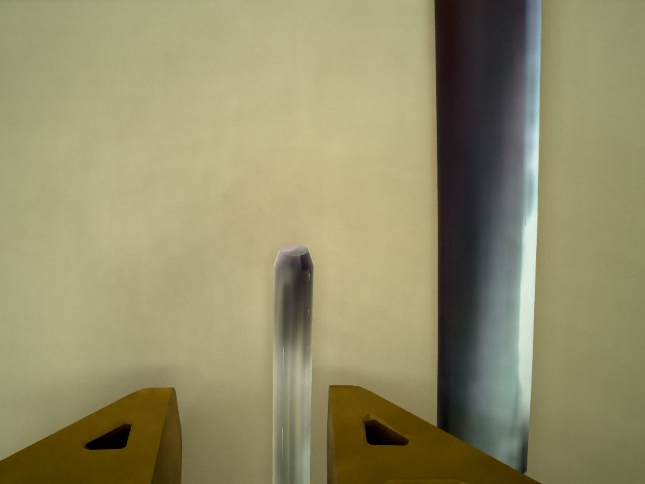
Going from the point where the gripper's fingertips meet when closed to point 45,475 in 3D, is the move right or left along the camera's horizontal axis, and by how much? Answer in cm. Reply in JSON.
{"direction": "left", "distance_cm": 2.0}

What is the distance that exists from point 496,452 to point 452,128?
4.1 cm

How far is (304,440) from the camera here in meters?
0.11

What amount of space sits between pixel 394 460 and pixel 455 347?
2.0cm

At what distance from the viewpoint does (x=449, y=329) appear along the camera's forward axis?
103 millimetres

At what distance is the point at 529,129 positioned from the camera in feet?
0.30

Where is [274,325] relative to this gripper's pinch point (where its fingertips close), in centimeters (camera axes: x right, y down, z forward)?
(0.3, -1.1, -0.4)

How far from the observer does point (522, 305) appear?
9.8 centimetres

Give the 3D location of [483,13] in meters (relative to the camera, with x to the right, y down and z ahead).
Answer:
(0.017, -0.025, 0.089)

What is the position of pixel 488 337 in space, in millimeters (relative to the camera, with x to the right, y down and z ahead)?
(20, 11, 100)

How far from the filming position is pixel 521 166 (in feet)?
0.30

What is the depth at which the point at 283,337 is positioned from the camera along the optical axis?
10.2 centimetres

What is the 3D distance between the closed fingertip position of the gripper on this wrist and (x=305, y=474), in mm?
12

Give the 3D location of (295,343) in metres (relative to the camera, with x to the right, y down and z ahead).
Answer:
(-0.003, 0.013, 0.102)

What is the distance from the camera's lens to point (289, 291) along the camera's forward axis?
10.0cm

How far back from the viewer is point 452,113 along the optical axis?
0.10 m

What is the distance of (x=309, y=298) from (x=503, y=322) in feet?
0.08

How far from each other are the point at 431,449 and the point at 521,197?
30 millimetres

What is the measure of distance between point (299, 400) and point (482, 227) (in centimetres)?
3.2

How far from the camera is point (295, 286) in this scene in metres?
0.10
